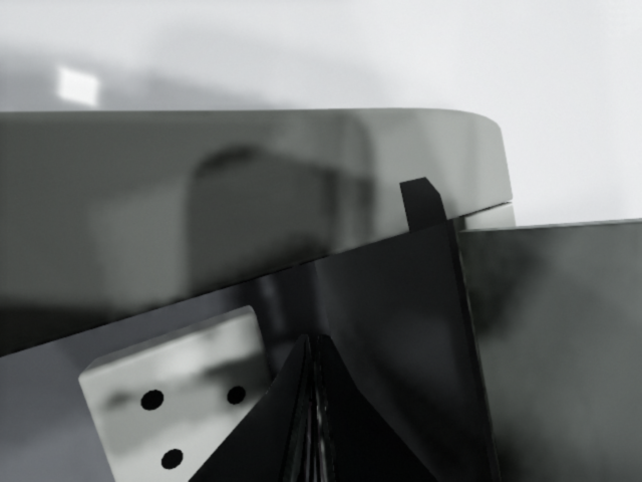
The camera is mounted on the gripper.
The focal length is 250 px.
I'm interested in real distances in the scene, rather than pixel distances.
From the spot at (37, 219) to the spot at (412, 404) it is 7.8 centimetres.
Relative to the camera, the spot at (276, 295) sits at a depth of 10.2 centimetres.
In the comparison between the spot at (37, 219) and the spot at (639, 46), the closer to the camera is the spot at (37, 219).
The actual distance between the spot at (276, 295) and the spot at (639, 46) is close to 13.1 centimetres.
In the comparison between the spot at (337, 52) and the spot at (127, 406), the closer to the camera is the spot at (337, 52).
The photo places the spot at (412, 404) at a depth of 6.5 centimetres.
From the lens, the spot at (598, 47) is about 6.0 centimetres away.
